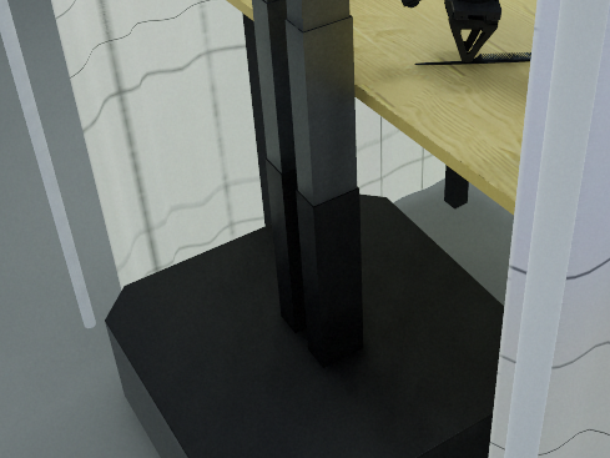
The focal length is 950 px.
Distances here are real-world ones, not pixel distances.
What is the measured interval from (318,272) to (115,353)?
0.494 metres

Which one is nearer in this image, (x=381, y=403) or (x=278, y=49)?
(x=278, y=49)

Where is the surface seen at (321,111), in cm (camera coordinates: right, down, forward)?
(2.2, -15.9, 128.7)

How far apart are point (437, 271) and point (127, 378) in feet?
1.938

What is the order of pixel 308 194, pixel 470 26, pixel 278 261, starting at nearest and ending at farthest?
pixel 470 26, pixel 308 194, pixel 278 261

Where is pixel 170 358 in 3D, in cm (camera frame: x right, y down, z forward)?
(-22.7, 21.9, 164.9)

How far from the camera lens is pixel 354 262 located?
4.921 ft

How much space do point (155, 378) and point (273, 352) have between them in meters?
0.200

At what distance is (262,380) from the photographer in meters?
1.601

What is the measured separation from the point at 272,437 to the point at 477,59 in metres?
0.661

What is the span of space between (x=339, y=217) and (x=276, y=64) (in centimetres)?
25.2

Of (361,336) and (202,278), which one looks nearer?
(361,336)

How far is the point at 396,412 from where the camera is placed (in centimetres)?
153.3

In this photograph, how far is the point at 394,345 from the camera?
64.56 inches

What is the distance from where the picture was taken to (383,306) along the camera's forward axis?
171.0 centimetres

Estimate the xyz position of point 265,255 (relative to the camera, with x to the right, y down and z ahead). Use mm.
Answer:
(-76, 50, 1829)

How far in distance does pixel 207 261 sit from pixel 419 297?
0.409 m

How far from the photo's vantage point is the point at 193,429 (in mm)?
1535

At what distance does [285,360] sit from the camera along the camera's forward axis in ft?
5.349

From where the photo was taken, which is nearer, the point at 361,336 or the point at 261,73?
the point at 261,73

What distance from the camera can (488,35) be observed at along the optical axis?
1.304 m

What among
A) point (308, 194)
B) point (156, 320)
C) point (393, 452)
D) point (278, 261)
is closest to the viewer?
point (308, 194)

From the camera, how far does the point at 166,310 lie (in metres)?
1.736
